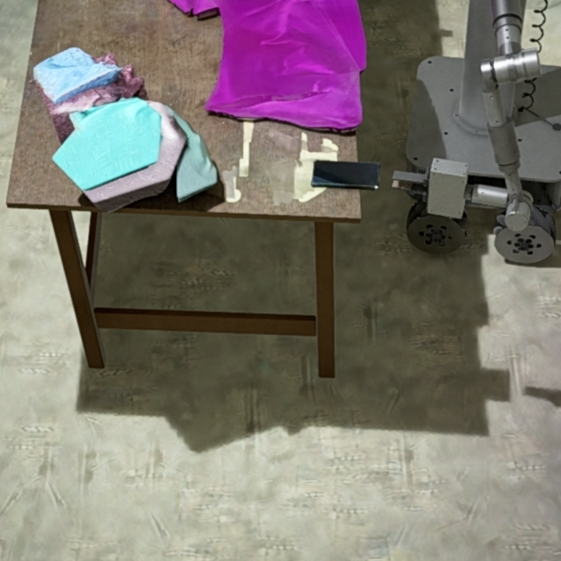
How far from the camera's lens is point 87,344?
390.4cm

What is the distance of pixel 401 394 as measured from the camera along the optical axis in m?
3.90

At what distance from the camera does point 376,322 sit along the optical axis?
4066 mm

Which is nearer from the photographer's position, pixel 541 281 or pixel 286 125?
pixel 286 125

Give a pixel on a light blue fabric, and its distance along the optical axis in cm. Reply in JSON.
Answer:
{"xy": [63, 70], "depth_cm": 339.8}

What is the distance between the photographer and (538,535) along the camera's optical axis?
3.61 meters

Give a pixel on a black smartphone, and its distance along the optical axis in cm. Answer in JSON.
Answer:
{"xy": [346, 173], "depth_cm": 332.7}

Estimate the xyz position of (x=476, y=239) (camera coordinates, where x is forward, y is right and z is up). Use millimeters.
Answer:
(4250, 605, 125)

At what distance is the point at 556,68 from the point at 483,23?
0.57m

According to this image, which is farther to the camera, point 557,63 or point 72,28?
point 557,63

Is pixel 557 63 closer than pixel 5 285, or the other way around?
pixel 5 285

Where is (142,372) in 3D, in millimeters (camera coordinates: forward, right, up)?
(3985, -400, -268)

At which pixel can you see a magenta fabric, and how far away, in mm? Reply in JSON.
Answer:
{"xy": [306, 78], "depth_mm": 3533}

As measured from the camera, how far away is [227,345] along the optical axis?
4.03 m

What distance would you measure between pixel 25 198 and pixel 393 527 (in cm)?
128.8

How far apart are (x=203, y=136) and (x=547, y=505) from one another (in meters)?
1.33

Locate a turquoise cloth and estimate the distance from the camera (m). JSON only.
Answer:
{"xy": [102, 154], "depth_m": 3.202}

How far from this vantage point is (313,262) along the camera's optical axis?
4217mm

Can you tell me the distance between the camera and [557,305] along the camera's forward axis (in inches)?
160.72

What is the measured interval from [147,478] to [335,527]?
1.749ft

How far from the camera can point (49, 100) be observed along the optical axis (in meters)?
3.35
